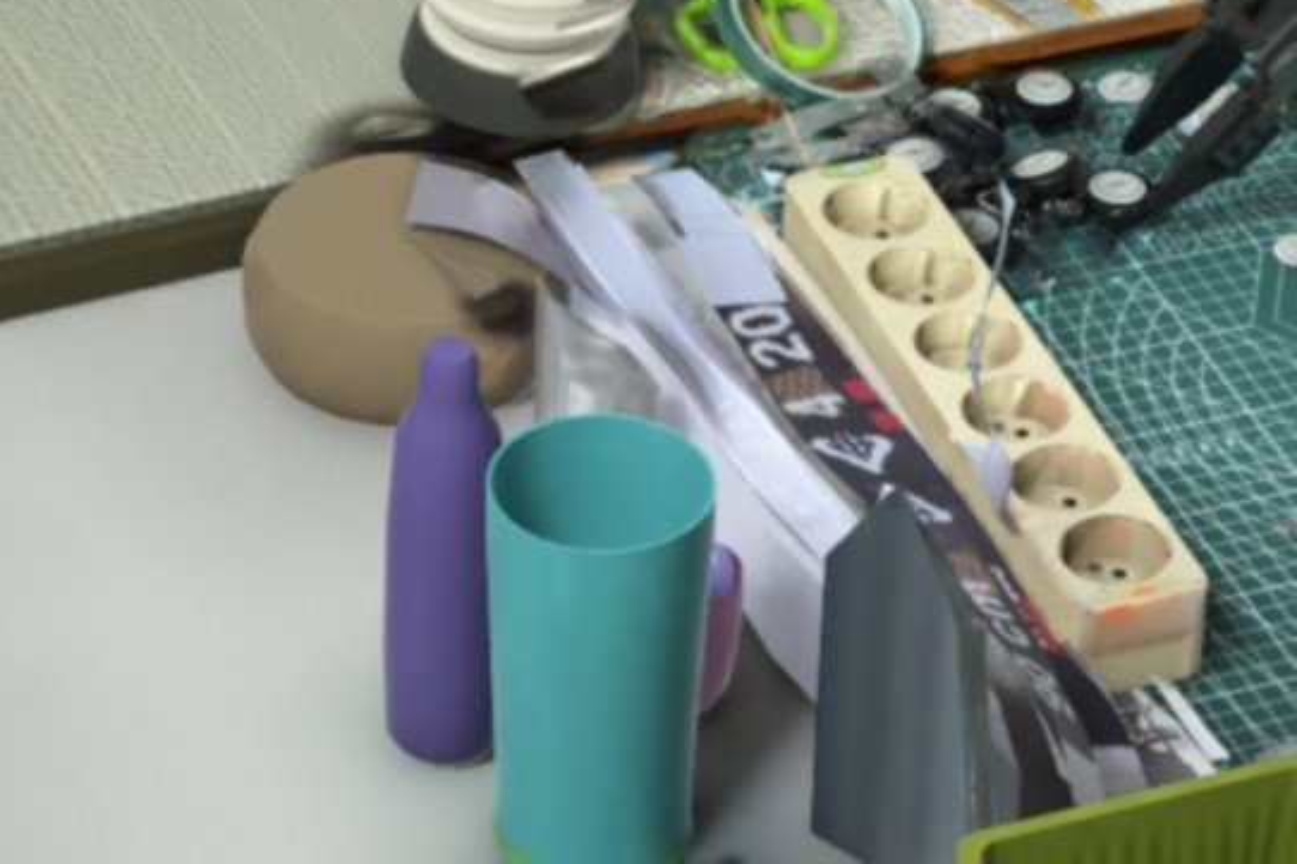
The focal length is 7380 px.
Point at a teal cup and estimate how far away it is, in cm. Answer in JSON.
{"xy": [568, 757], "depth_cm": 250.5}
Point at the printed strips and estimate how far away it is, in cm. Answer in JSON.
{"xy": [845, 427], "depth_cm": 269.6}
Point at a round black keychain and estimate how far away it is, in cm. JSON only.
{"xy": [1121, 197], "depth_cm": 284.6}
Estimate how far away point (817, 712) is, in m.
2.535
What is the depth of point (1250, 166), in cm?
289.6
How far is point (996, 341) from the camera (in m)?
2.745
